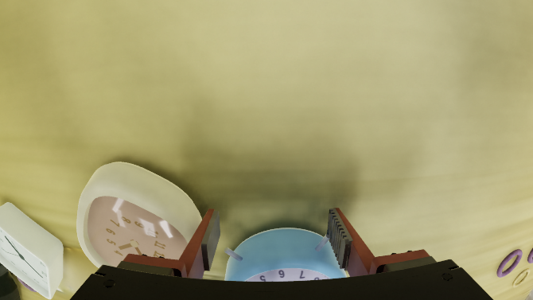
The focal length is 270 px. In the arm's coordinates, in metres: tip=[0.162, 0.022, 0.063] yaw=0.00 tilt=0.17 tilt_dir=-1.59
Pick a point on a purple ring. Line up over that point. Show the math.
Purple ring: pixel (509, 257)
Where the gripper would land: (273, 213)
Offset right in the picture ~ 0.281 m
Offset up in the picture ~ -0.095 m
Picture right, in the arm's axes = (cos(yaw), sin(yaw)) = (cos(0.00), sin(0.00)) = (1.000, 0.000)
Picture up, in the arm's axes = (-sin(yaw), cos(yaw)) = (0.000, 1.000)
Move = offset right * picture right + offset up * picture up = 0.281 * (1.000, 0.000) + (-0.095) * (0.000, 1.000) = (0.281, -0.095) m
Target = tip + move = (0.162, 0.022) + (0.281, -0.095) = (0.443, -0.073) m
Length of the move = sqrt(0.281**2 + (-0.095)**2) = 0.297 m
Lined up to begin with (within 0.02 m)? 0.297 >= 0.02, so no
